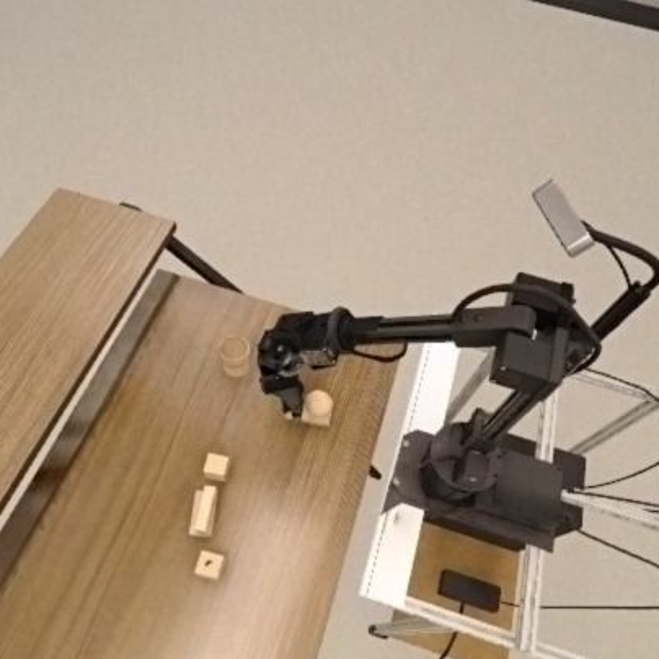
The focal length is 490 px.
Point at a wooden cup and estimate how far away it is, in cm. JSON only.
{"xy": [230, 356], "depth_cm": 78.4}
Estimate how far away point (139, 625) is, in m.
0.625
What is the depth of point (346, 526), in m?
0.701
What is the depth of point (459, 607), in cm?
117.5
